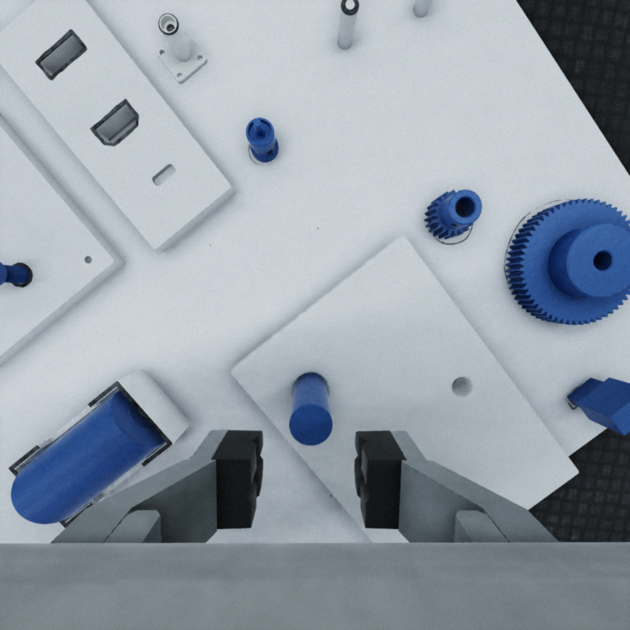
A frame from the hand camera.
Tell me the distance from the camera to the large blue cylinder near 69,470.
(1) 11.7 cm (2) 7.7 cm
1
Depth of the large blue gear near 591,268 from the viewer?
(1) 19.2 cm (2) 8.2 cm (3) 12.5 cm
3
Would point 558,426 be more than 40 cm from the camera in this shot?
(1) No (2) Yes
1
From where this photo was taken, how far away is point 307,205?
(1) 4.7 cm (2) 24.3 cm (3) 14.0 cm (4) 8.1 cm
3
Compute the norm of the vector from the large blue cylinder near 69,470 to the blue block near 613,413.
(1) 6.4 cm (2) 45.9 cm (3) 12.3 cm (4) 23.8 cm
4
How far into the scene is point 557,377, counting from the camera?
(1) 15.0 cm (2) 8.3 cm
1
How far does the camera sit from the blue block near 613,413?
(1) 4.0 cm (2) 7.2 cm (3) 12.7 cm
3
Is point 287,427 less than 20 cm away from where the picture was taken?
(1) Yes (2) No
1
